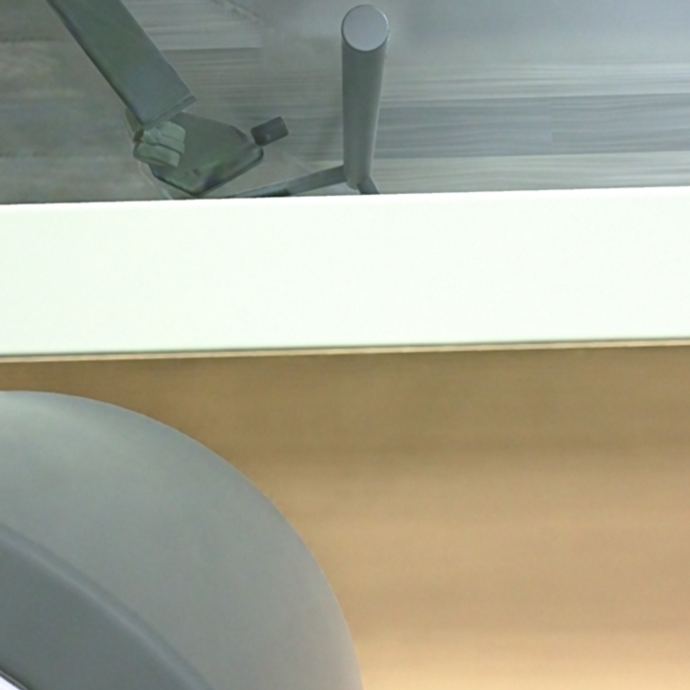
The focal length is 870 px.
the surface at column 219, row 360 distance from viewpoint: 7.1 inches.
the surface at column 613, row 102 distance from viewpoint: 38.6 inches.
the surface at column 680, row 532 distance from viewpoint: 7.1 inches.
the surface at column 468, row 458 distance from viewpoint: 7.1 inches.
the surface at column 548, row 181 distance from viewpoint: 38.5 inches.
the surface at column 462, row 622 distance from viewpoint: 7.0 inches.
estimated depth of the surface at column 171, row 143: 36.8 inches.
